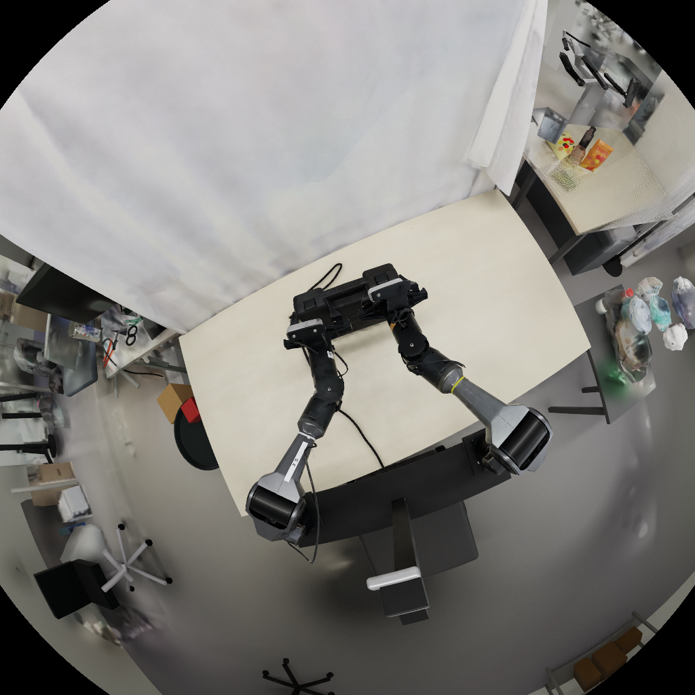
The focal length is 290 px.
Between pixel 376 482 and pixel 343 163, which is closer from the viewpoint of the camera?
pixel 343 163

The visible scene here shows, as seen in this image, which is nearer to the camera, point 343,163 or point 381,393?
point 343,163

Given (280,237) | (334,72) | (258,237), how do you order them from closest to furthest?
(334,72)
(258,237)
(280,237)

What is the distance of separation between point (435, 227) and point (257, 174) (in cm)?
64.6

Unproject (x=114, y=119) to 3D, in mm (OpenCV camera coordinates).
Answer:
(-362, -353, 243)

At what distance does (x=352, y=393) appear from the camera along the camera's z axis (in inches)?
34.13

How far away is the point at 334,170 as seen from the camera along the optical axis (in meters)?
0.597

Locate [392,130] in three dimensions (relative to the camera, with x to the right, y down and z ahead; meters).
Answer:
(0.103, -0.496, 0.530)

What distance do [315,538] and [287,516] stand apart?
47.8 cm

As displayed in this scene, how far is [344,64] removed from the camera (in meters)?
0.334

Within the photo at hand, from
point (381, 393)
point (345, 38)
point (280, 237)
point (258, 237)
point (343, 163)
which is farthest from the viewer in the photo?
point (381, 393)

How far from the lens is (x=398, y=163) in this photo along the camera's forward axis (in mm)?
651

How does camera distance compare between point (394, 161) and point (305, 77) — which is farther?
point (394, 161)

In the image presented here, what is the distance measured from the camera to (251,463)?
2.851ft

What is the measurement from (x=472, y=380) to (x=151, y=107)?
1.004 metres

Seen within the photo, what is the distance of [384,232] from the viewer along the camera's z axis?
94.5 cm

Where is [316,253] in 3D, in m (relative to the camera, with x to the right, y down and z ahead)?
(-0.102, -0.312, 0.925)

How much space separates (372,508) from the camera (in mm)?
782

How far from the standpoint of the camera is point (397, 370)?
86.1cm

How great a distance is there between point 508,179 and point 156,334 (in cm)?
140.2

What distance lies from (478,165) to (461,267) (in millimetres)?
358

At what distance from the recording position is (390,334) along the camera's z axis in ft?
2.896

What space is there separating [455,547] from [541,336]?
87.4 cm
